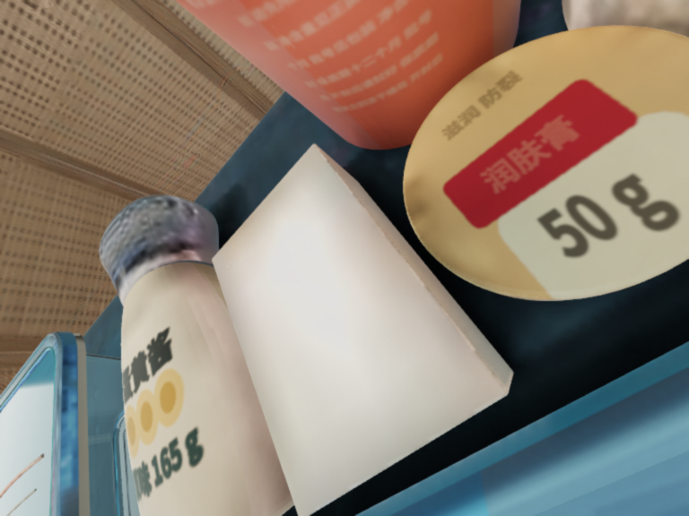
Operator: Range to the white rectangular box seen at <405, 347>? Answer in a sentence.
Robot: In camera coordinates, the white rectangular box seen at <405, 347> has a depth of 7 centimeters.
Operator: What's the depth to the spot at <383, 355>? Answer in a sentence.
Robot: Along the camera's viewing axis, the spot at <383, 355> is 7 centimeters out.
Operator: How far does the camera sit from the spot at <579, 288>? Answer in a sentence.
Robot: The spot at <579, 288> has a depth from the camera of 6 centimeters.
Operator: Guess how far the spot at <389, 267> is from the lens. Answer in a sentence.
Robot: Along the camera's viewing axis, the spot at <389, 267> is 8 centimeters out.
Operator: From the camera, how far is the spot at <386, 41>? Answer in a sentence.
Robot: The distance from the camera to the spot at <386, 41> is 7 centimeters.
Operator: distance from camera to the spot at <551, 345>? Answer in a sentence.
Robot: In this image, the depth of the spot at <551, 345> is roughly 8 centimeters.
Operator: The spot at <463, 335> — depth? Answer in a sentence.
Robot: Looking through the camera, the spot at <463, 335> is about 6 centimeters away.
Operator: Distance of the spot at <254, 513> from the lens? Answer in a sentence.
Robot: The distance between the camera and the spot at <254, 513> comes out to 8 centimeters.
